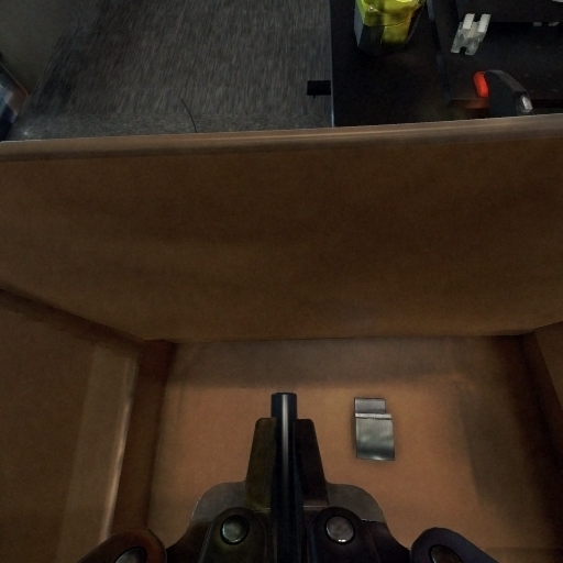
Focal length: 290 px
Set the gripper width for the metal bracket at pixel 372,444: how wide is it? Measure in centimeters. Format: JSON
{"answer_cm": 3.3}

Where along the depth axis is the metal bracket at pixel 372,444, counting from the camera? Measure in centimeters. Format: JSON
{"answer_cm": 24.8}

